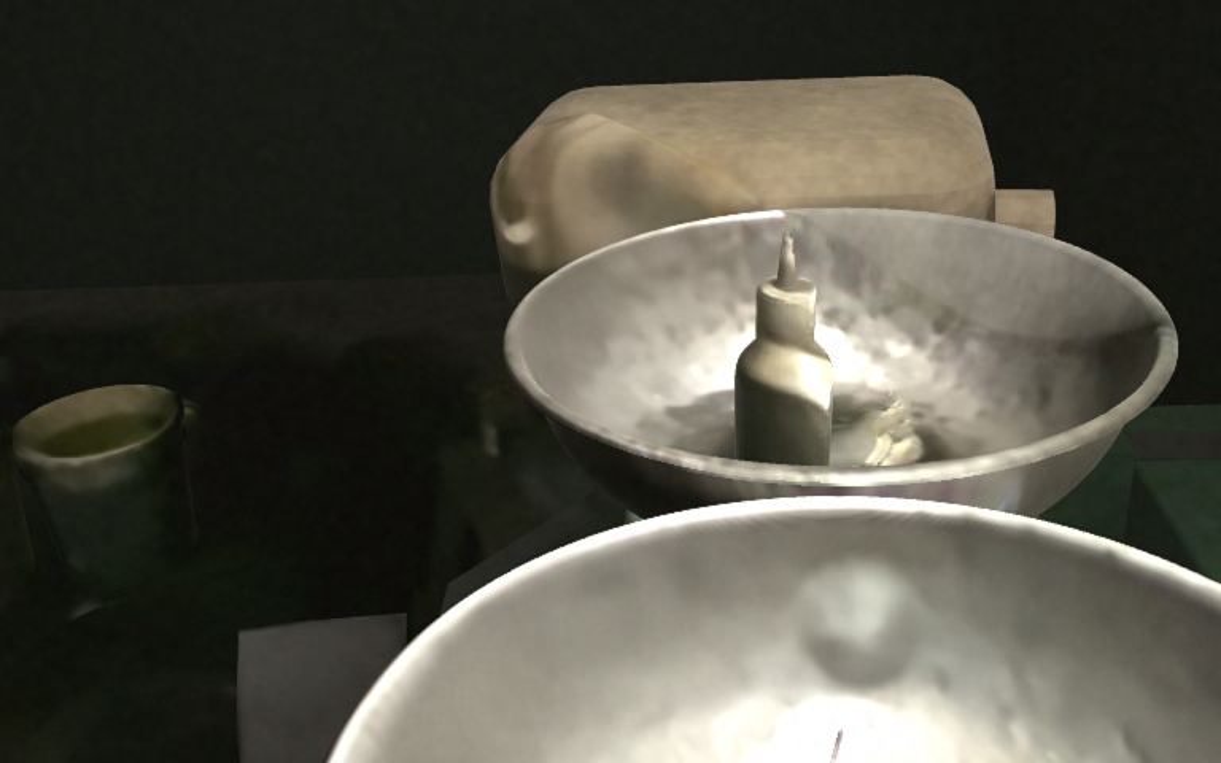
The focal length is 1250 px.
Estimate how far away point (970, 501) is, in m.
0.499
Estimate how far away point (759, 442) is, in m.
0.580
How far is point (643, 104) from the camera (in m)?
0.866
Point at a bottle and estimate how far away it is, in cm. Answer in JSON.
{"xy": [775, 364], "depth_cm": 56.2}
